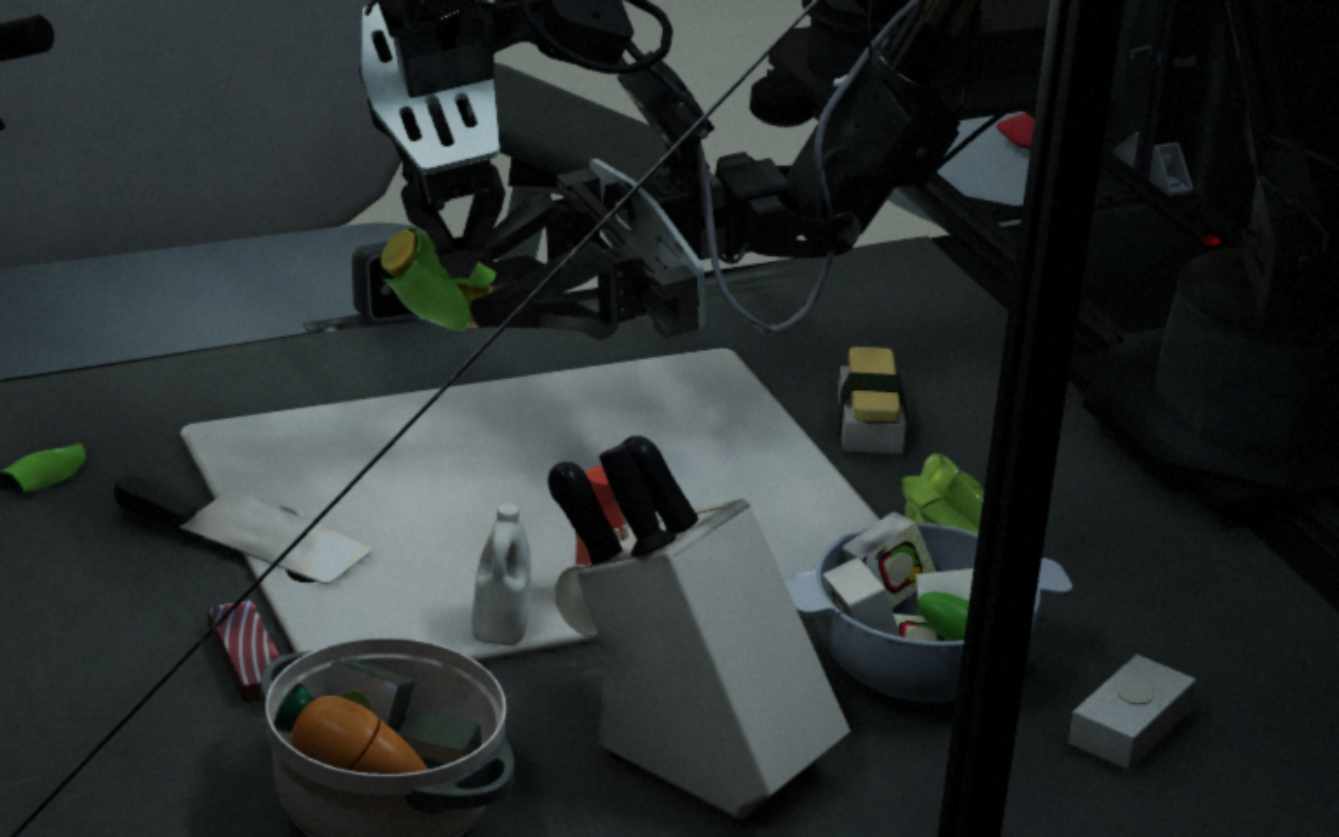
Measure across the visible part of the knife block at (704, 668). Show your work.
Actual size ~ 11.2 cm
Edge pixels: (601, 714), (803, 625)
Size in pixels = sqrt((803 - 601)**2 + (714 - 625)**2) = 221 px
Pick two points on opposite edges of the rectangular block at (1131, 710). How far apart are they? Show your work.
Actual size ~ 4.1 cm
Edge pixels: (1105, 683), (1159, 740)
Size in pixels = sqrt((1159 - 1105)**2 + (740 - 683)**2) = 79 px
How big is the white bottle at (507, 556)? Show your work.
Actual size ~ 7.6 cm
Edge pixels: (496, 645), (514, 505)
Size in pixels = sqrt((514 - 496)**2 + (645 - 505)**2) = 141 px
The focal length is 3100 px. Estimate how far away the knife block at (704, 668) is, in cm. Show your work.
Distance from the camera = focal length * actual size / size in pixels = 3100 * 11.2 / 221 = 157.1 cm
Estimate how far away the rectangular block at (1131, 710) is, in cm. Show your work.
Distance from the camera = focal length * actual size / size in pixels = 3100 * 4.1 / 79 = 160.9 cm
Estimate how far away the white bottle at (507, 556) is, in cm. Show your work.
Distance from the camera = focal length * actual size / size in pixels = 3100 * 7.6 / 141 = 167.1 cm
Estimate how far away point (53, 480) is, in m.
1.777
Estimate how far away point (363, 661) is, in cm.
153.8
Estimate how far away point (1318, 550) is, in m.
1.798
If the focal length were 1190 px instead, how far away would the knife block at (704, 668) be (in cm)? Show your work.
Distance from the camera = focal length * actual size / size in pixels = 1190 * 11.2 / 221 = 60.3 cm
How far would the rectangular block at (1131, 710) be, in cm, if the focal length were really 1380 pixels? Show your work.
Distance from the camera = focal length * actual size / size in pixels = 1380 * 4.1 / 79 = 71.6 cm
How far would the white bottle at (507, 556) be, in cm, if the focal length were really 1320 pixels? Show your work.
Distance from the camera = focal length * actual size / size in pixels = 1320 * 7.6 / 141 = 71.1 cm
